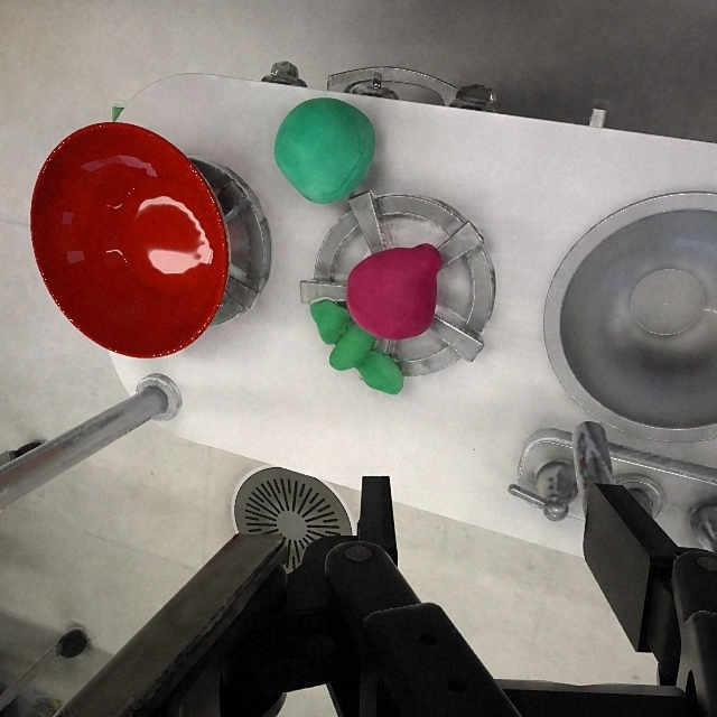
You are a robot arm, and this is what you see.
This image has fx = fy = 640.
Along the viewing direction, how far away is the point at (106, 620), in mm? Digits only.
Answer:
1356
Camera distance of the green ball seen at (315, 138), in mm? Digits only.
Answer:
393
Depth of the red bowl seen at (132, 233) from the viewer, in mm? Digits only.
Answer:
492
I'd like to know which is nearer the camera: the point at (645, 636) or the pink toy radish seen at (397, 294).
Answer:
point at (645, 636)
The point at (92, 201): less than 300 millimetres from camera?
Answer:
no
Compute the norm of the vector from the pink toy radish seen at (397, 294) to the green ball seen at (315, 138). Measure in mm. Digits only.
Answer:
107
